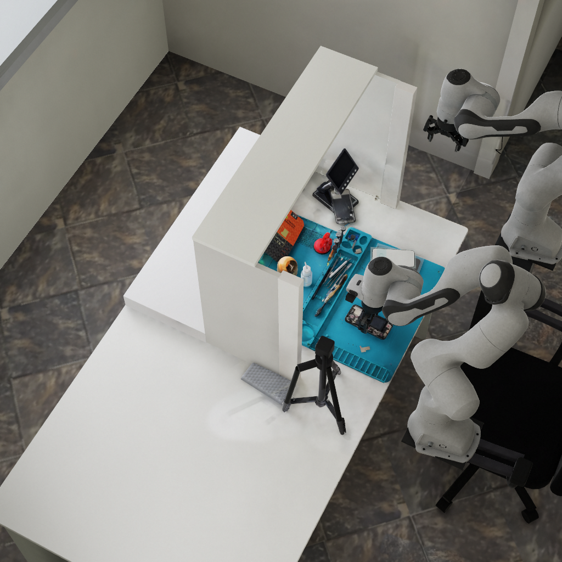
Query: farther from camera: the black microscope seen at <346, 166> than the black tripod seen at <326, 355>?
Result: Yes
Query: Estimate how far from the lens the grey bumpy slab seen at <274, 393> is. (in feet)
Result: 11.0
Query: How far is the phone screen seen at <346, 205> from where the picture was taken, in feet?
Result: 12.3
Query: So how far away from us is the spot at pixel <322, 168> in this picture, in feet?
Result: 12.4
